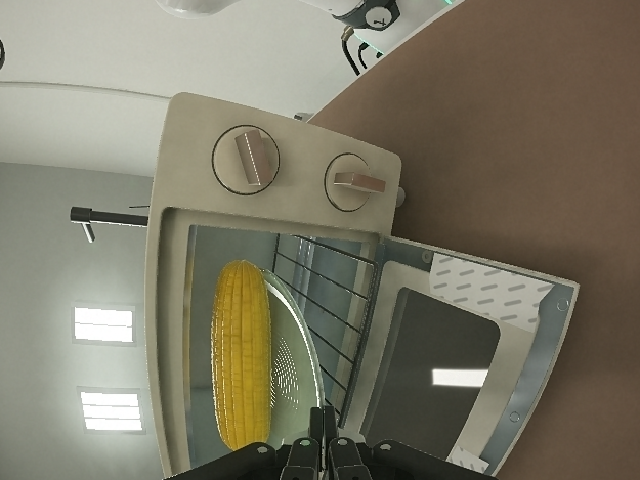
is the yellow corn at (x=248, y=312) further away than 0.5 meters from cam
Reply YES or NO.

NO

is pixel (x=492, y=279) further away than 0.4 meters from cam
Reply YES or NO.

NO

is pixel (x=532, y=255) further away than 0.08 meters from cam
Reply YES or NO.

YES

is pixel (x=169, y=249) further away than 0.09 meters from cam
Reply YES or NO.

YES

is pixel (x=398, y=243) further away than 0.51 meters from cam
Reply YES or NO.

NO

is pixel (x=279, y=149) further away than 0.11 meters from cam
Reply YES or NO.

YES

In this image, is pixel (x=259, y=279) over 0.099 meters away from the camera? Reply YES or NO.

YES

